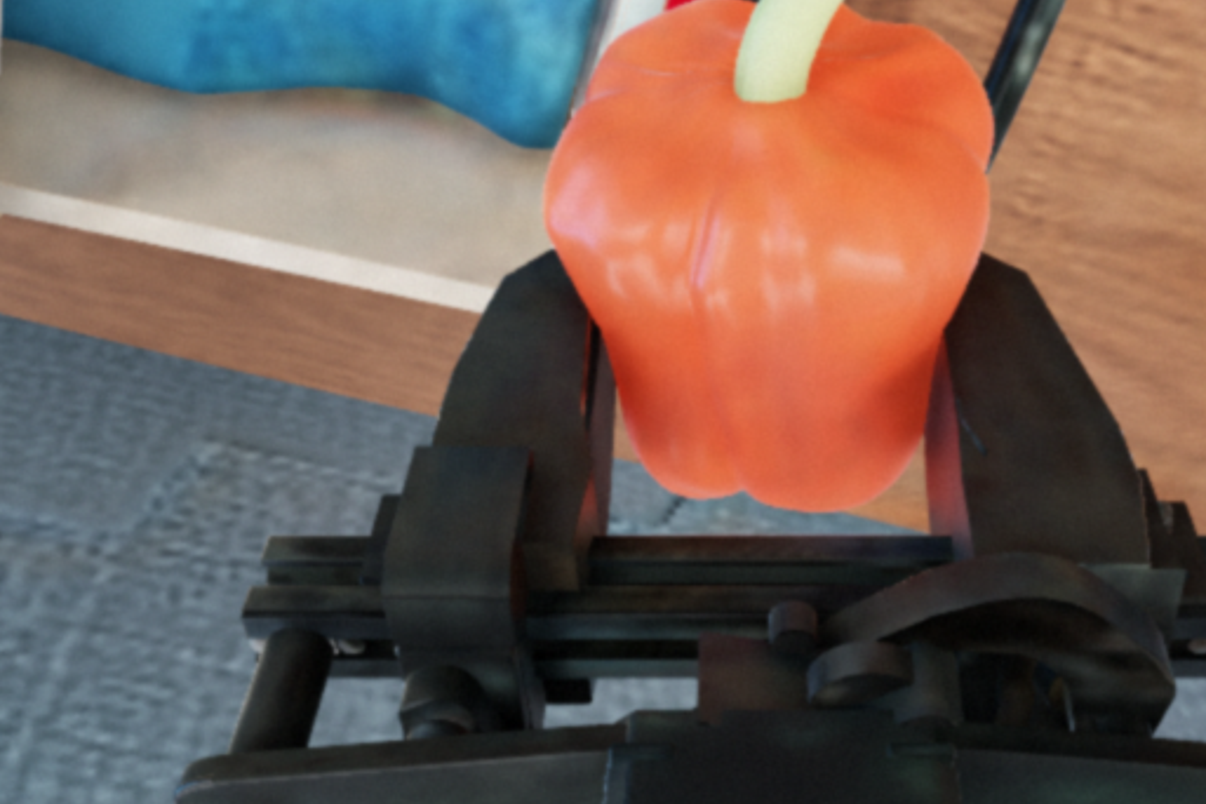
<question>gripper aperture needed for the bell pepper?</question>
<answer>~1.9 inches</answer>
